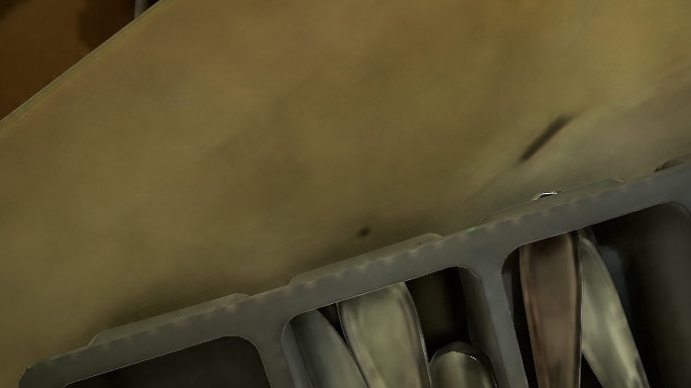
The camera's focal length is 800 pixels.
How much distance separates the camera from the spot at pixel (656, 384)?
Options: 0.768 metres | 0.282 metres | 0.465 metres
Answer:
0.282 metres
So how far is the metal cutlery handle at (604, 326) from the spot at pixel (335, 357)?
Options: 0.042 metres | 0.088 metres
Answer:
0.088 metres
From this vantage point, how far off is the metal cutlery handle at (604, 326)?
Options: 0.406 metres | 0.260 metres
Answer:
0.260 metres
